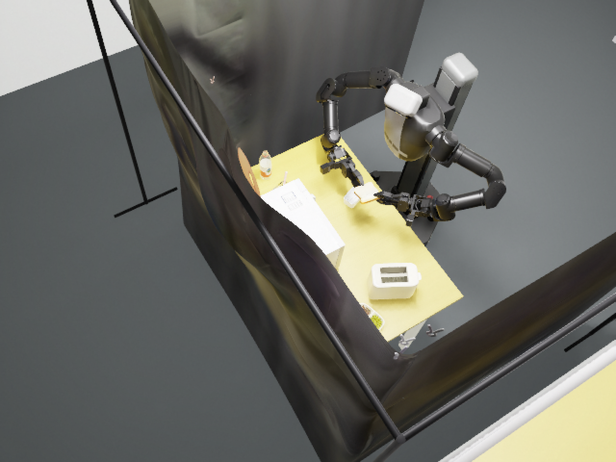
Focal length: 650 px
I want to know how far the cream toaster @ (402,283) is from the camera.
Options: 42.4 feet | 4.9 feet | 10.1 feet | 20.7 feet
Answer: 10.1 feet
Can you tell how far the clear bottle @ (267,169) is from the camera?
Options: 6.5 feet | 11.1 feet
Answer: 11.1 feet
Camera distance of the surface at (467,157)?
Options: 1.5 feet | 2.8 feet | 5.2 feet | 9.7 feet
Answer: 9.7 feet
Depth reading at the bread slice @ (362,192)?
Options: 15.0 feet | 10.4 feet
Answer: 10.4 feet
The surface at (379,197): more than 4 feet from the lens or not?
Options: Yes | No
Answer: Yes
